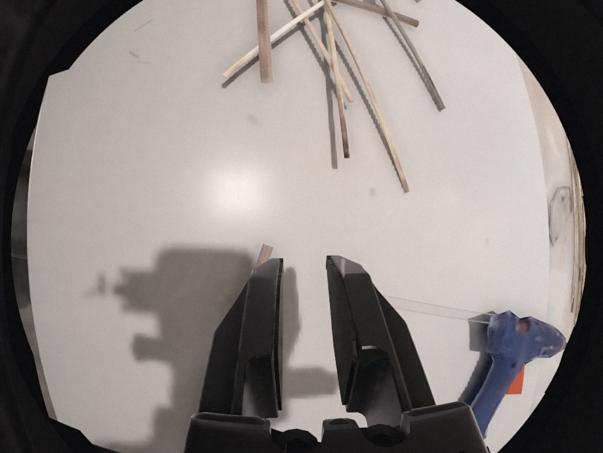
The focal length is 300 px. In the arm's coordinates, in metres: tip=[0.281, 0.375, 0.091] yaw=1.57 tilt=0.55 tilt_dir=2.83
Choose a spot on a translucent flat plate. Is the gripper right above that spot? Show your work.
Translucent flat plate: at (559, 215)
Where the gripper would land: (283, 256)
Error right in the image: about 0.267 m
Error up in the image: about 0.034 m
Image right, in the arm's axes = (cos(yaw), sin(yaw)) = (cos(1.57), sin(1.57)) = (0.001, 1.000)
Image up, in the arm's axes = (-sin(yaw), cos(yaw)) = (-1.000, 0.001)
Move = error right * image right + error up * image up = 0.267 * (0.001, 1.000) + 0.034 * (-1.000, 0.001) = (-0.034, 0.267) m
Goal = tip + move = (0.281, 0.375) + (-0.034, 0.267) = (0.247, 0.642) m
Length of the move = sqrt((-0.034)^2 + 0.267^2) = 0.269 m
Lined up (within 0.02 m)? 0.269 >= 0.02, so no
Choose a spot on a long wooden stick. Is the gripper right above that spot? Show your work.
Long wooden stick: at (343, 31)
Where the gripper would land: (283, 256)
Error right in the image: about 0.030 m
Error up in the image: about 0.137 m
Image right, in the arm's axes = (cos(yaw), sin(yaw)) = (cos(1.57), sin(1.57)) = (0.001, 1.000)
Image up, in the arm's axes = (-sin(yaw), cos(yaw)) = (-1.000, 0.001)
Move = error right * image right + error up * image up = 0.030 * (0.001, 1.000) + 0.137 * (-1.000, 0.001) = (-0.137, 0.030) m
Goal = tip + move = (0.281, 0.375) + (-0.137, 0.030) = (0.144, 0.405) m
Length of the move = sqrt((-0.137)^2 + 0.030^2) = 0.140 m
Lined up (within 0.02 m)? 0.140 >= 0.02, so no
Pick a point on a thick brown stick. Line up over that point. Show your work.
Thick brown stick: at (265, 35)
Where the gripper would land: (283, 256)
Error right in the image: about -0.017 m
Error up in the image: about 0.120 m
Image right, in the arm's axes = (cos(yaw), sin(yaw)) = (cos(1.57), sin(1.57)) = (0.001, 1.000)
Image up, in the arm's axes = (-sin(yaw), cos(yaw)) = (-1.000, 0.001)
Move = error right * image right + error up * image up = -0.017 * (0.001, 1.000) + 0.120 * (-1.000, 0.001) = (-0.120, -0.017) m
Goal = tip + move = (0.281, 0.375) + (-0.120, -0.017) = (0.161, 0.358) m
Length of the move = sqrt((-0.120)^2 + (-0.017)^2) = 0.121 m
Lined up before moving (within 0.02 m)? 0.121 >= 0.02, so no
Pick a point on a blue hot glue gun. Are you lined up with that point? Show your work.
Blue hot glue gun: at (529, 337)
Where the gripper would land: (283, 256)
Error right in the image: about 0.186 m
Error up in the image: about -0.066 m
Image right, in the arm's axes = (cos(yaw), sin(yaw)) = (cos(1.57), sin(1.57)) = (0.001, 1.000)
Image up, in the arm's axes = (-sin(yaw), cos(yaw)) = (-1.000, 0.001)
Move = error right * image right + error up * image up = 0.186 * (0.001, 1.000) + (-0.066) * (-1.000, 0.001) = (0.066, 0.186) m
Goal = tip + move = (0.281, 0.375) + (0.066, 0.186) = (0.347, 0.561) m
Length of the move = sqrt(0.066^2 + 0.186^2) = 0.197 m
Lined up (within 0.02 m)? 0.197 >= 0.02, so no
